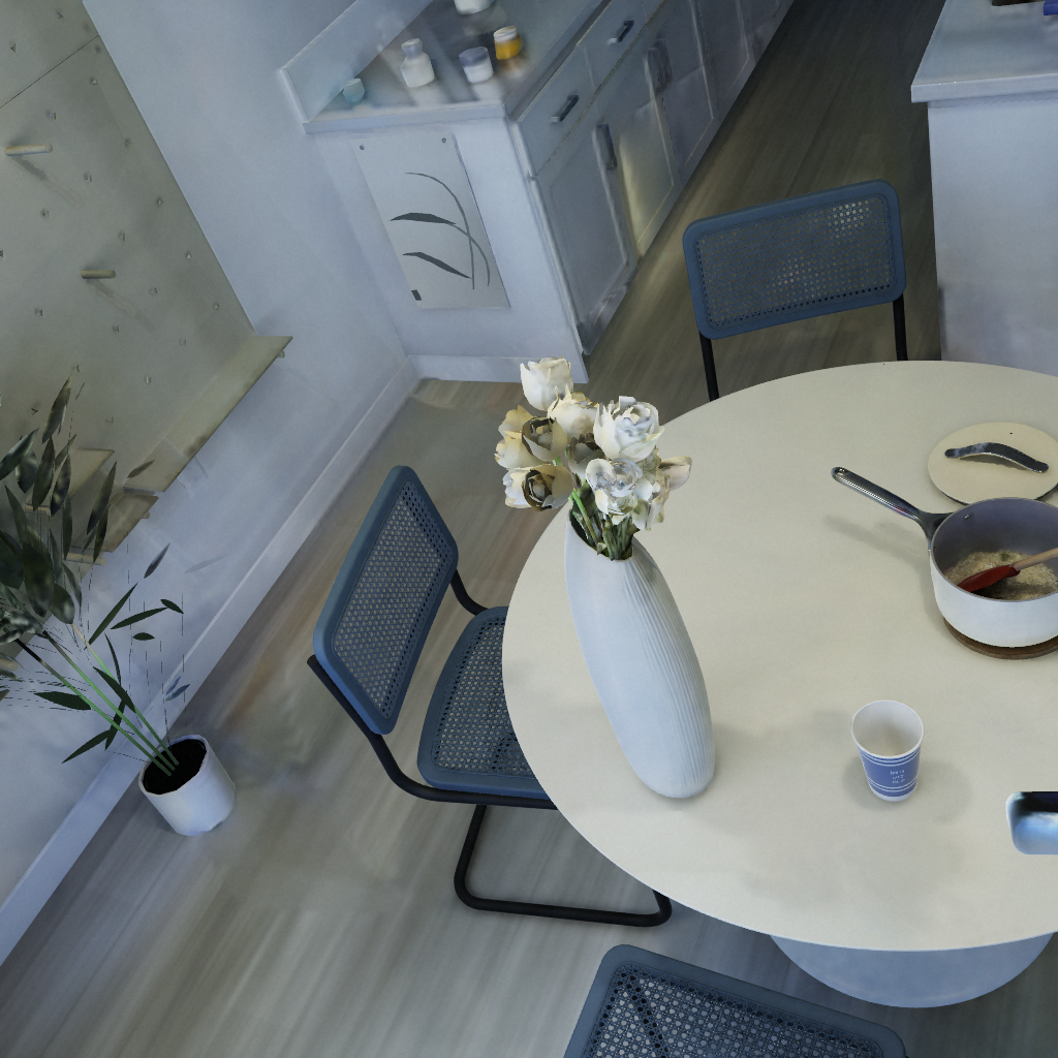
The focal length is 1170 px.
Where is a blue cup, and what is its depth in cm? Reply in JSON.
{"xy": [899, 734], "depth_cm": 148.1}
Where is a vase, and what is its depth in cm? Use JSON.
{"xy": [636, 670], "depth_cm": 136.1}
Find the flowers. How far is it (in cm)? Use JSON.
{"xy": [587, 440], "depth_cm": 123.7}
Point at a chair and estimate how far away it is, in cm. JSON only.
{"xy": [349, 690], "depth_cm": 192.4}
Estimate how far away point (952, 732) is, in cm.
152.8
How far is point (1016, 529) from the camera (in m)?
1.667
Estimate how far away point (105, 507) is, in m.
2.349
